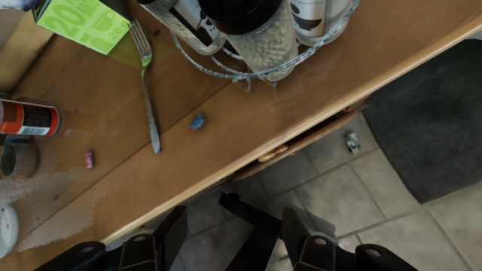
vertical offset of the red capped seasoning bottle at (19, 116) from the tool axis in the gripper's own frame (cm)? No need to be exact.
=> Up: 8 centimetres.
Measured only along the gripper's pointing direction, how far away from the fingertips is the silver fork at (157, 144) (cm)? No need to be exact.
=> Around 11 centimetres.
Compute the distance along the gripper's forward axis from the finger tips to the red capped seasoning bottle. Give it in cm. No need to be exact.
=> Around 15 centimetres.
